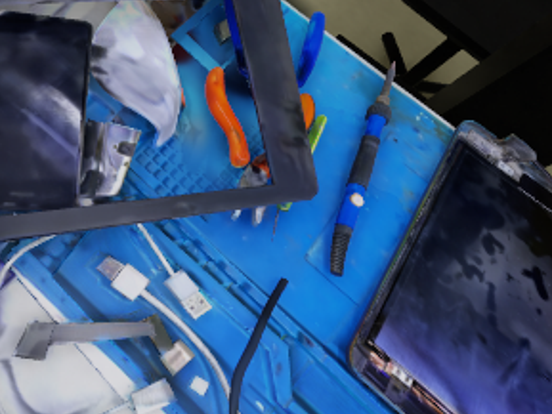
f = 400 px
Which is farther out, the black smartphone near (33, 54) or the crumpled white wrapper near (134, 27)? Answer in a sentence.
Answer: Of the black smartphone near (33, 54) and the crumpled white wrapper near (134, 27), the one farther from the camera is the crumpled white wrapper.
Looking at this photo, is the point at (8, 277) or the point at (195, 319) farther from where the picture was taken? Answer in a sentence.
Answer: Measured from the camera, the farther of the point at (8, 277) and the point at (195, 319) is the point at (195, 319).
Would you say the point at (356, 84) is behind the point at (342, 334), depth-wise, from the camera's view? Answer yes or no.
Answer: yes
Let me know the depth of the point at (367, 384). Answer in a sentence.
Answer: By my estimate, the point at (367, 384) is 26.6 centimetres from the camera.
Range to the point at (75, 23)? Answer in a sentence.
Answer: The point at (75, 23) has a depth from the camera of 23.4 centimetres.
